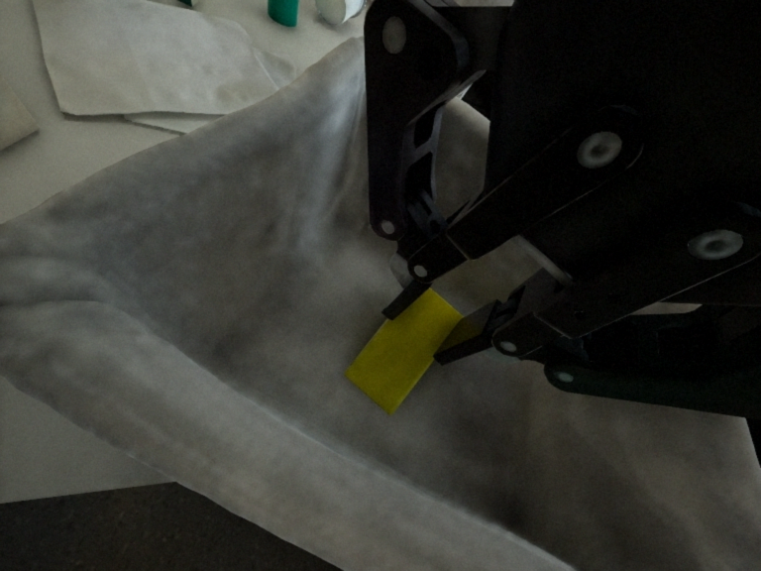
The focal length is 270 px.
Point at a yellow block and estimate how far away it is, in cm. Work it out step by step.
Location: (390, 377)
Endpoints: (366, 395), (442, 299)
Size in pixels = sqrt((442 - 366)**2 + (395 - 299)**2) = 122 px
Actual size ~ 5.9 cm
Distance from the camera = focal length * actual size / size in pixels = 270 * 5.9 / 122 = 13.1 cm
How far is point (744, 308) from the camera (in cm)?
6.5
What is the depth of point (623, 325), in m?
0.091
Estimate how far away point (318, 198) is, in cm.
12.4
